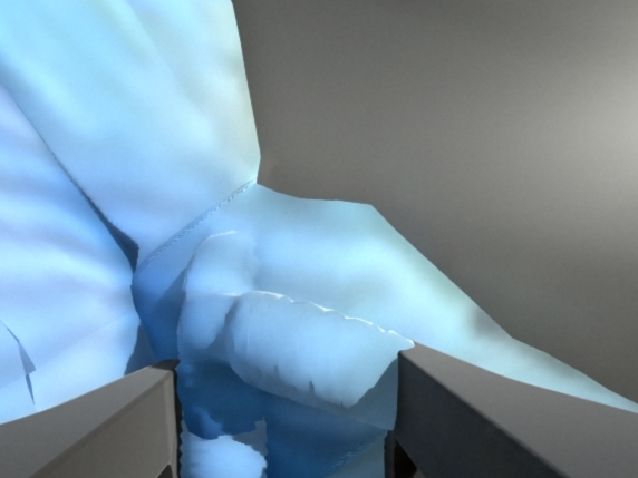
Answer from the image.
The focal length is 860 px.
If you stretched a string from the surface at (320, 378) straight to the surface at (115, 286), how long would it be? (in centimeters) Round it. Return JSON.
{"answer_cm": 4}
What is the Euclidean distance between the surface at (618, 75) and the surface at (374, 272)? (in centimeters) Round it. Return JSON.
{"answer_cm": 9}
I'd like the distance from the camera to the surface at (320, 378). (in centimeters) Round it. Return JSON.
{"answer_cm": 8}
How far away from the viewer does the surface at (115, 286) sit? (in centimeters) Round it. Return JSON.
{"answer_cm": 11}
distance from camera to the surface at (599, 184)? (in centimeters) Round it. Return JSON.
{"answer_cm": 17}
Which one is deeper in the image, the surface at (374, 272) or the surface at (618, 75)? Return JSON.
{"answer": "surface at (618, 75)"}
Which of the surface at (209, 40) and the surface at (219, 273) is at the greater distance from the camera? Return JSON.
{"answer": "surface at (209, 40)"}
If you stretched a string from the surface at (219, 273) straight to the surface at (599, 184), how long would it be? (in centimeters) Round it. Return JSON.
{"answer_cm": 10}
